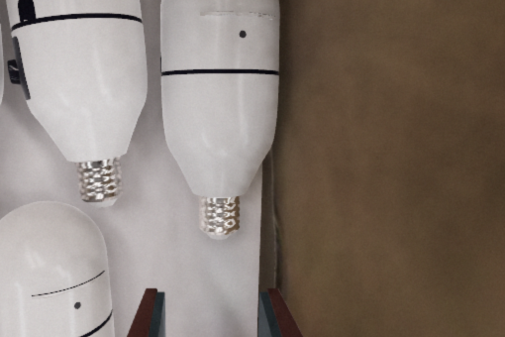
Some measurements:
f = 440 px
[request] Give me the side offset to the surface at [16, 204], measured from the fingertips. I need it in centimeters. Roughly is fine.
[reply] Left by 11 cm
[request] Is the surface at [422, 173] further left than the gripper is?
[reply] No
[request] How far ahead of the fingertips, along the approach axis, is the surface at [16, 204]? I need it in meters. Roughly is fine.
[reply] 0.10 m
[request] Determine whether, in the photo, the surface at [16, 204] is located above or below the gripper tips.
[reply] Above
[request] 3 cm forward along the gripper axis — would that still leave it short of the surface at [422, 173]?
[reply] No
